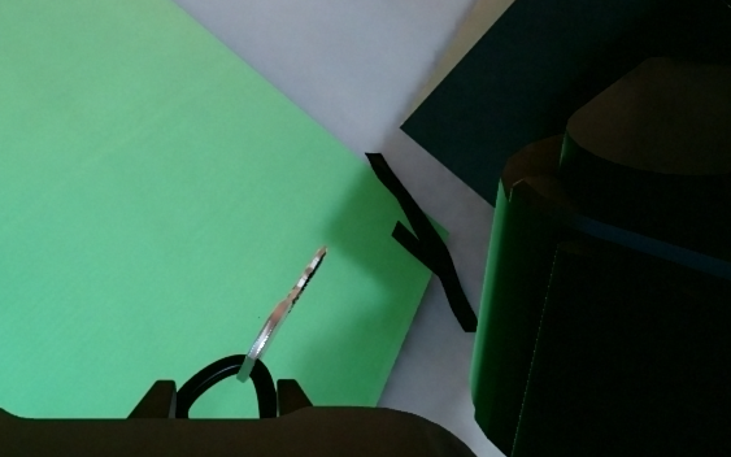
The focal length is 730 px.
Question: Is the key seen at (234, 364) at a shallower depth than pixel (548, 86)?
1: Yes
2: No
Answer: 1

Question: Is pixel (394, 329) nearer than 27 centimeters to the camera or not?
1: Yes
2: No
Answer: 2

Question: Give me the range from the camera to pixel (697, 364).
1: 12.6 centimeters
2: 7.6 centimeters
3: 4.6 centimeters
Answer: 1

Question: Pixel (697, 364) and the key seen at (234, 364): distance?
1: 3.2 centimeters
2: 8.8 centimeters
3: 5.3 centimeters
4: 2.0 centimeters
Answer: 2

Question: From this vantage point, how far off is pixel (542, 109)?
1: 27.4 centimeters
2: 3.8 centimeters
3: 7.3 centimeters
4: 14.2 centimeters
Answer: 1

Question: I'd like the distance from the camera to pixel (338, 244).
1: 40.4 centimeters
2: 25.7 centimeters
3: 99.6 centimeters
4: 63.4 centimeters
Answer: 1

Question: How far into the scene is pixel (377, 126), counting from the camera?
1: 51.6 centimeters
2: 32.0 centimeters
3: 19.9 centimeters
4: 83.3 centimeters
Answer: 1

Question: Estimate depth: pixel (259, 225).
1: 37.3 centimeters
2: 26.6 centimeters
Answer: 1

